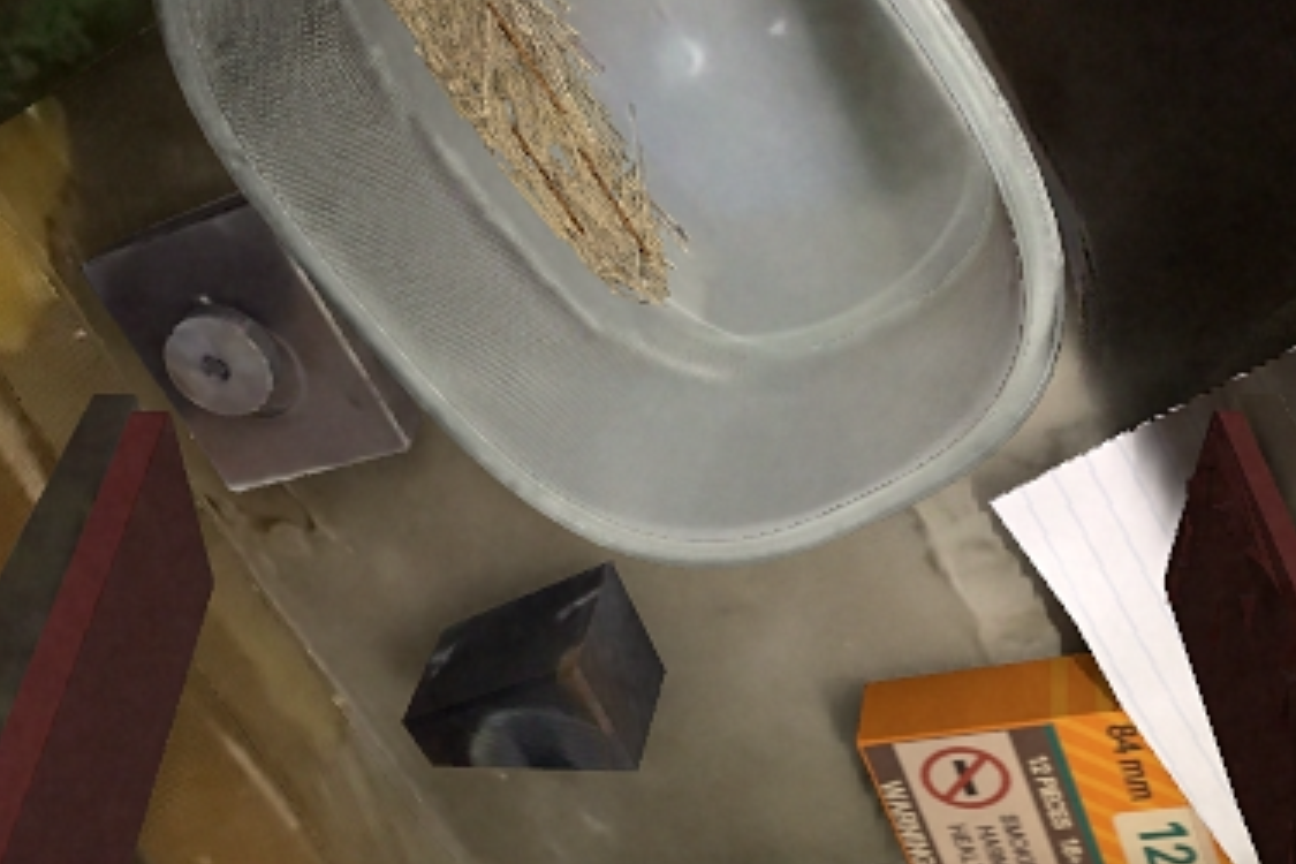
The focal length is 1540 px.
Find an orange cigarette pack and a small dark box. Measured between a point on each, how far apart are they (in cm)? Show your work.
Orange cigarette pack: at (1014, 765), depth ≈ 32.9 cm
Small dark box: at (506, 689), depth ≈ 33.5 cm
Gap across the image ≈ 11.0 cm
Depth gap = 33.5 − 32.9 = 0.6 cm
Total distance = √(gap across the image² + depth gap²) = √(11.0² + 0.6²) = 11.0 cm
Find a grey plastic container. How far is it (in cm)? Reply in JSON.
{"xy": [879, 136], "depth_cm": 28.5}
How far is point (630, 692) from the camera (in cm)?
34.6
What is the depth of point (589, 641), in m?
0.33
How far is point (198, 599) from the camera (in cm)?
13.2
